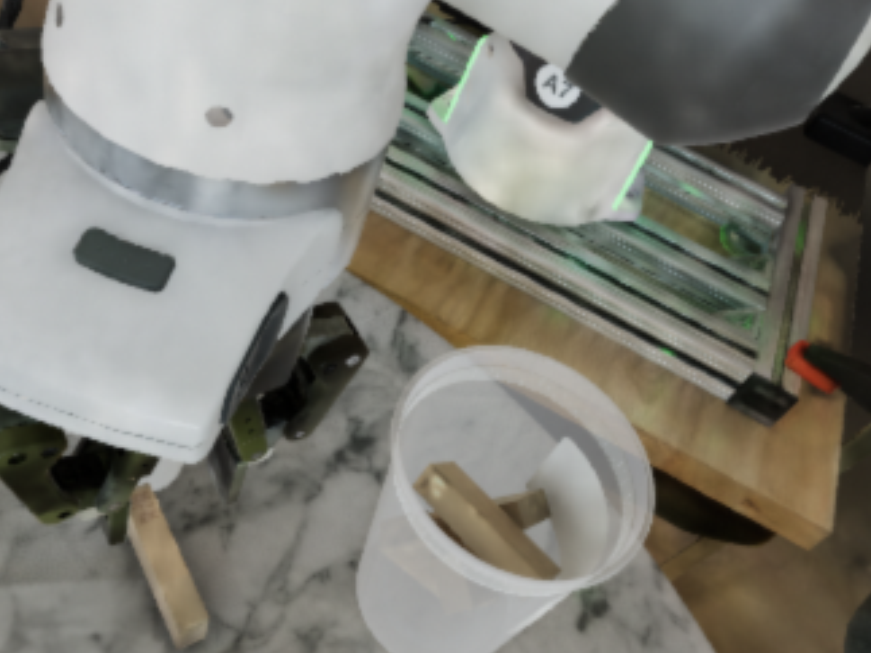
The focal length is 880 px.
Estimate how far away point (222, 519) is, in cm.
45.7
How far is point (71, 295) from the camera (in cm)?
18.5
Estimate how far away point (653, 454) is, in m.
0.64
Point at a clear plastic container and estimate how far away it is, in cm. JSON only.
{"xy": [446, 613], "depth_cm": 37.6}
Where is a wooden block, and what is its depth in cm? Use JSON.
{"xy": [187, 627], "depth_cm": 39.1}
